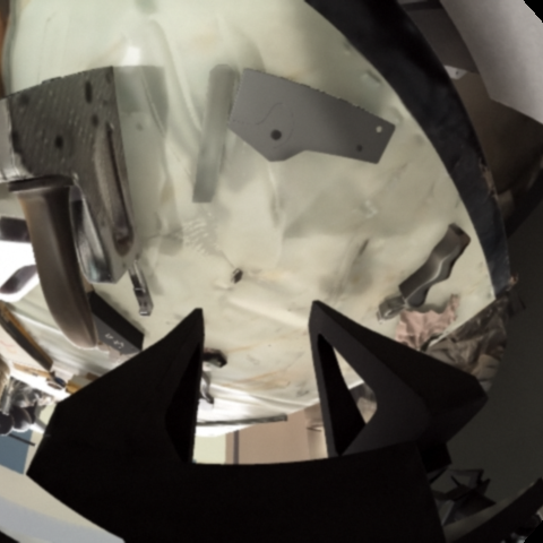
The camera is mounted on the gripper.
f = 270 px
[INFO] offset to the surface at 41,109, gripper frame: 8.5 cm left, 9.2 cm up, 0.7 cm forward.
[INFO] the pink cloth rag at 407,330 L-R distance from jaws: 22.0 cm right.
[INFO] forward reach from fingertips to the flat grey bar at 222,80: 8.0 cm.
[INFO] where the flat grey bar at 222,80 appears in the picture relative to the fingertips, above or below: Above.
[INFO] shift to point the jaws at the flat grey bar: 1.7 cm left, 10.4 cm up.
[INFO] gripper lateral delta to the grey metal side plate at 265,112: 0.6 cm right.
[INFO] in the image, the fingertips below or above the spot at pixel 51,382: Above.
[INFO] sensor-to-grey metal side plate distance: 12.6 cm.
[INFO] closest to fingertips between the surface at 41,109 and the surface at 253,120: The surface at 253,120.
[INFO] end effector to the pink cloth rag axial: 13.7 cm.
